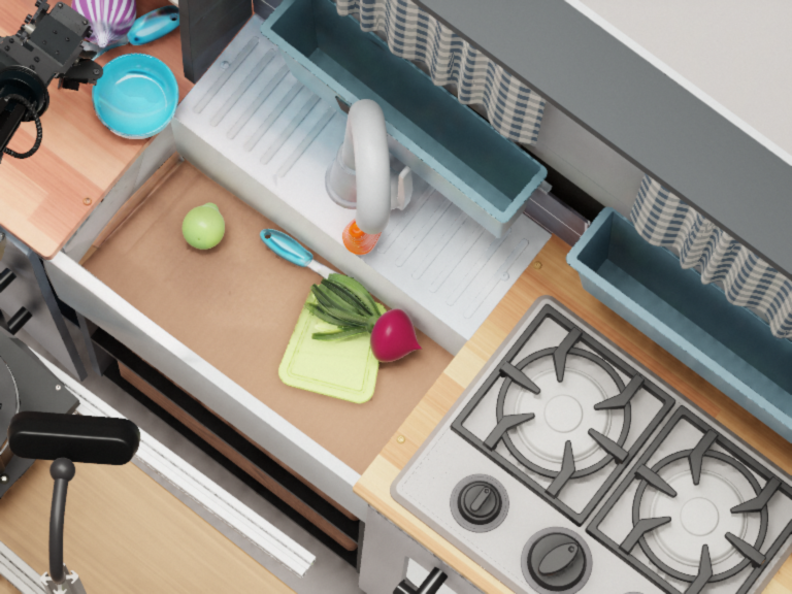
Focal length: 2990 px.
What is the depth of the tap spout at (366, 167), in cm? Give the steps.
Physical size ≈ 10.5 cm
Opposite edges: (361, 100), (372, 234)
Size in pixels = √((372 − 361)² + (234 − 100)²) = 134 px
Distance = focal length × physical size ÷ size in pixels = 2990 × 10.5 ÷ 134 = 234.3 cm
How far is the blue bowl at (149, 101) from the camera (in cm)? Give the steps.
Physical size ≈ 7.5 cm
Opposite edges: (115, 133), (156, 58)
Size in pixels = √((156 − 115)² + (133 − 58)²) = 85 px
Distance = focal length × physical size ÷ size in pixels = 2990 × 7.5 ÷ 85 = 263.8 cm
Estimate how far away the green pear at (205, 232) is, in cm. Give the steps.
Physical size ≈ 3.8 cm
Opposite edges: (193, 208), (213, 247)
Size in pixels = √((213 − 193)² + (247 − 208)²) = 44 px
Distance = focal length × physical size ÷ size in pixels = 2990 × 3.8 ÷ 44 = 258.2 cm
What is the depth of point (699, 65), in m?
3.122
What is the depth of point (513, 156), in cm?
237.3
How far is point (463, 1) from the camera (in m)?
2.021
